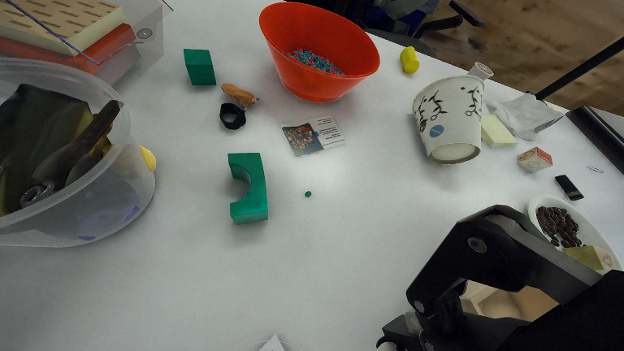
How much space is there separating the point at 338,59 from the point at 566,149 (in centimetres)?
59.8

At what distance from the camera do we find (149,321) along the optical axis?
5.11 inches

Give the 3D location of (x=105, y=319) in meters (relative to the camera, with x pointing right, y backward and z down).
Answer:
(-0.141, -0.125, 0.098)

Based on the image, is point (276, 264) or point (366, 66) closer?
point (276, 264)

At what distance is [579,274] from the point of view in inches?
2.01

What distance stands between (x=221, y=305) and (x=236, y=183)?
0.350ft

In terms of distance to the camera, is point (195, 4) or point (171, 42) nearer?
point (171, 42)

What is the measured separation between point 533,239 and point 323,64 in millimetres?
328

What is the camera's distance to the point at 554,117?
0.40 metres

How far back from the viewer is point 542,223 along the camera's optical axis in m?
0.28

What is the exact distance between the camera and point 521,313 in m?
0.20

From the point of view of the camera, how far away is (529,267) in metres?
0.06

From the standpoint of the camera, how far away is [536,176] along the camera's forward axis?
1.154ft

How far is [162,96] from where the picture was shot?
22.1cm

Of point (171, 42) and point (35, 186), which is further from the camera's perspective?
point (171, 42)

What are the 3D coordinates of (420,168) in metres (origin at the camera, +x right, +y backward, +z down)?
(0.164, -0.278, -0.010)

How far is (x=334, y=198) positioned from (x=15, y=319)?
24.3 centimetres
